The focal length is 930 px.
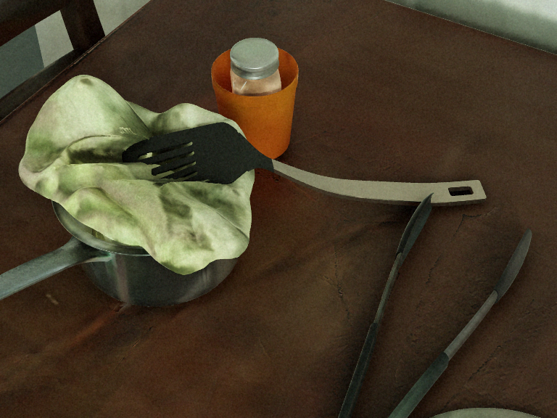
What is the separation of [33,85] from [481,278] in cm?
53.8

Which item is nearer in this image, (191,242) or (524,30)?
(191,242)

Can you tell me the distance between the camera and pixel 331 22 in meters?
1.014

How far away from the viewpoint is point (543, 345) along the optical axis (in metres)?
0.711

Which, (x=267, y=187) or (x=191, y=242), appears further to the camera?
(x=267, y=187)

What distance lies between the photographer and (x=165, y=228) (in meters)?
0.644

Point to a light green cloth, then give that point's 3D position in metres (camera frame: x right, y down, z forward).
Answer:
[179,226], at (-0.069, 0.012, 0.643)

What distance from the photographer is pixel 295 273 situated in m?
0.762

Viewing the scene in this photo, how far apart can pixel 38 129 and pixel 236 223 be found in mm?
192

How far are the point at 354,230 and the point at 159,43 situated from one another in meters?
0.334

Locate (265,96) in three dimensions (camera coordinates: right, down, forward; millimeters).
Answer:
(-11, -95, 791)

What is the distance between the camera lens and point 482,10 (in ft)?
3.322

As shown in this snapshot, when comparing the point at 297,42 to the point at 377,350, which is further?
the point at 297,42

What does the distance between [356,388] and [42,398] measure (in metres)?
0.230

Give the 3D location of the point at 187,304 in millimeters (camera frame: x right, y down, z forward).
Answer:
(-73, 76, 741)

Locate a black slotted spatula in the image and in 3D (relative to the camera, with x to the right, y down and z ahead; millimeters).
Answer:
(218, 146), at (-47, -48, 723)

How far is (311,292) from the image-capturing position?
748 mm

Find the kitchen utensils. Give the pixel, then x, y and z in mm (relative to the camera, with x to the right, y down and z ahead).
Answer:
(407, 402), at (90, 136, 651)

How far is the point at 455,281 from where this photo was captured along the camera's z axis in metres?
0.756

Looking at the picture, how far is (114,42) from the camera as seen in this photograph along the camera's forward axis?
38.99 inches
